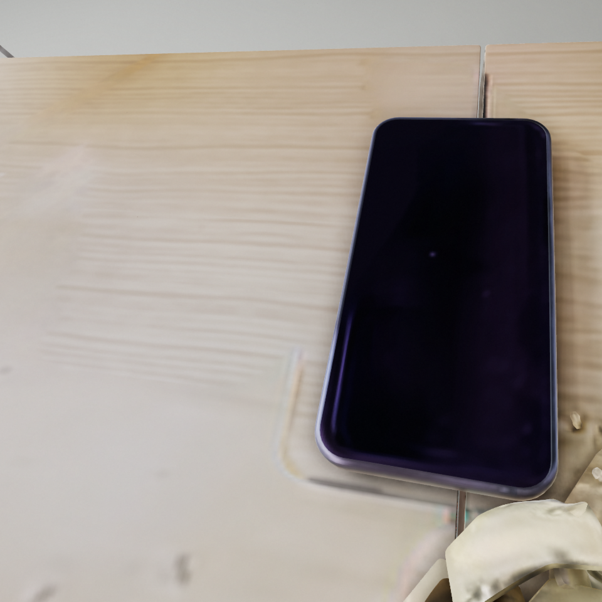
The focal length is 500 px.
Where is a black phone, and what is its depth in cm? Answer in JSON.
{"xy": [463, 196], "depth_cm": 19.5}
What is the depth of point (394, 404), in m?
0.161
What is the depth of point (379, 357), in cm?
16.9
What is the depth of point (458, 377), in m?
0.162
